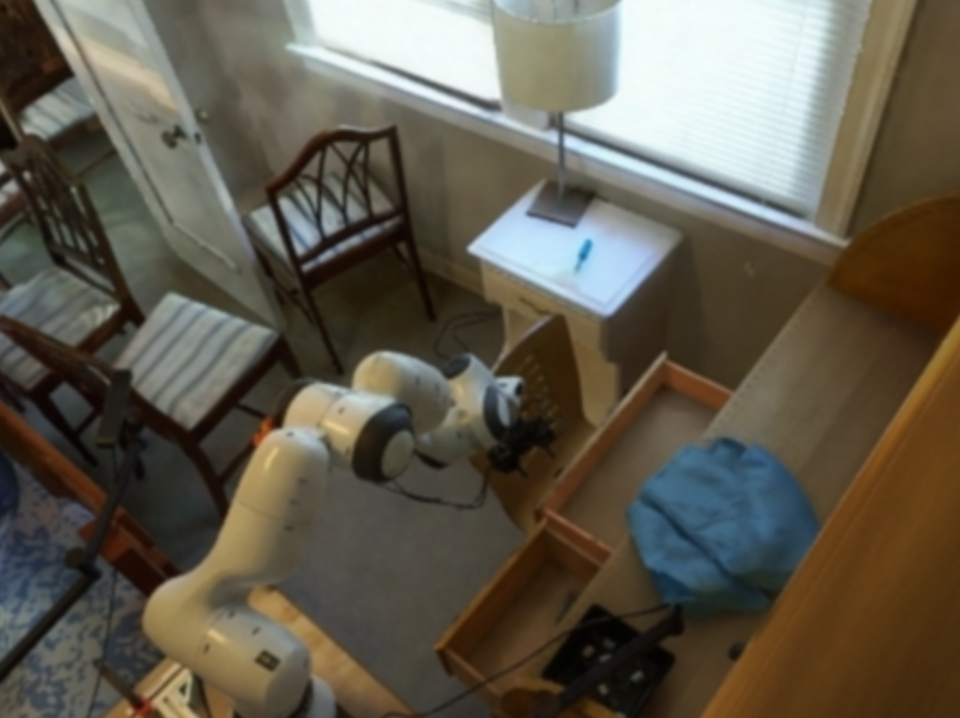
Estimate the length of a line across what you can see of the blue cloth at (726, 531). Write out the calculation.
True size: about 35.2 cm
Endpoints: (686, 446), (763, 609)
Size in the image = sqrt((763 - 686)^2 + (609 - 446)^2) = 180 px
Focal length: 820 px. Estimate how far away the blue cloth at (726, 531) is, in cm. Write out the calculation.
Depth = focal length * true size / size in the image = 820 * 35.2 / 180 = 160.4 cm
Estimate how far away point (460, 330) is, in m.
3.030
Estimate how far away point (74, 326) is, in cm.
267.3
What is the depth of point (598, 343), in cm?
218.9
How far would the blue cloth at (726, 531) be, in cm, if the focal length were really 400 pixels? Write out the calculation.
Depth = focal length * true size / size in the image = 400 * 35.2 / 180 = 78.2 cm
